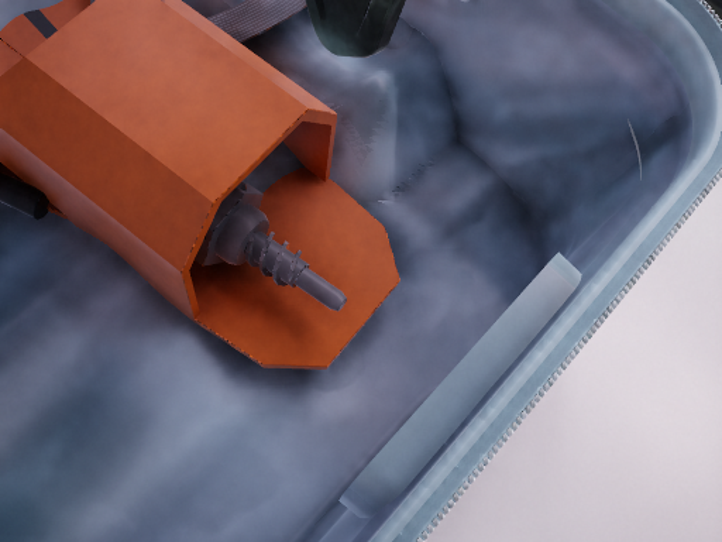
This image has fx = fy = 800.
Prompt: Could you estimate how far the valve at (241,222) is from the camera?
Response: 27.6 centimetres.

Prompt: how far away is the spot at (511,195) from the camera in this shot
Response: 33.6 centimetres.

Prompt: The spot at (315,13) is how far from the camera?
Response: 14.4 centimetres.

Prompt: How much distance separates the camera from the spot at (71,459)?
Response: 27.6 centimetres.

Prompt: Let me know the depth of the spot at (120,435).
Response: 28.0 centimetres.

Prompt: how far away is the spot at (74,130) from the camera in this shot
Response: 24.9 centimetres.

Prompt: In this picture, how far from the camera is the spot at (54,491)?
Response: 27.1 centimetres.

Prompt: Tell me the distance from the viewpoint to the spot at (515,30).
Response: 28.6 centimetres.

